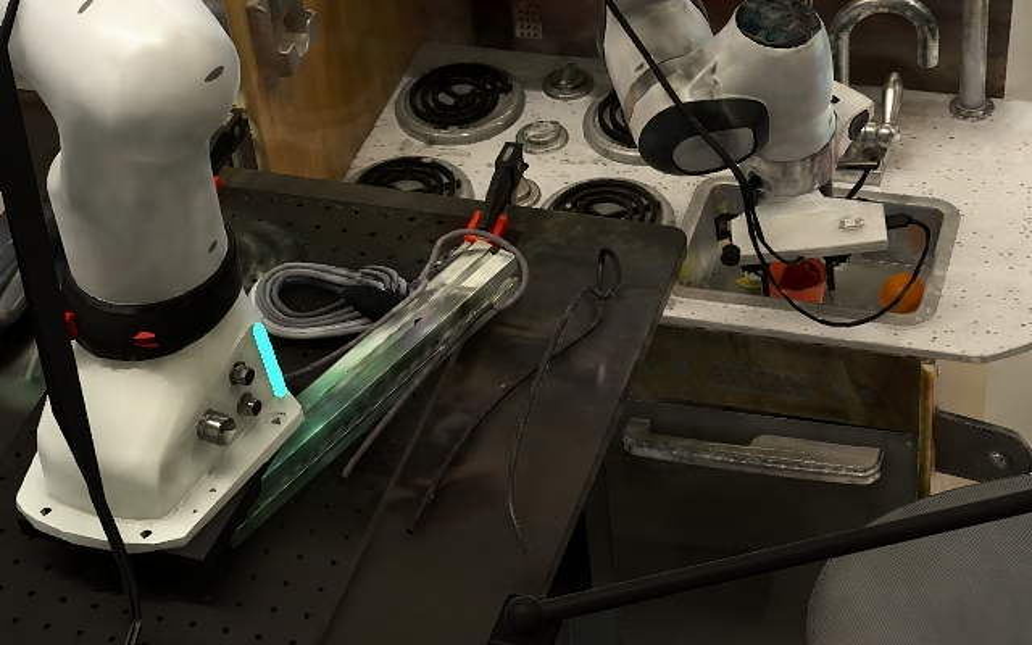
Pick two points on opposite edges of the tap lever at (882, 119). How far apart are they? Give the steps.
Actual span ≈ 6.8 cm
Edges: (881, 146), (886, 79)
Apparent span = √((886 − 881)² + (146 − 79)²) = 67 px
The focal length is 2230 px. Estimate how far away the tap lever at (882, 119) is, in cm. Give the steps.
Depth = focal length × actual span ÷ apparent span = 2230 × 6.8 ÷ 67 = 226.3 cm
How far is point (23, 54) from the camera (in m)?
1.392
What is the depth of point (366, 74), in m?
2.251
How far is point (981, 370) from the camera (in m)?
2.395
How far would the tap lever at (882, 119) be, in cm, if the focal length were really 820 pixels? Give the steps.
Depth = focal length × actual span ÷ apparent span = 820 × 6.8 ÷ 67 = 83.2 cm
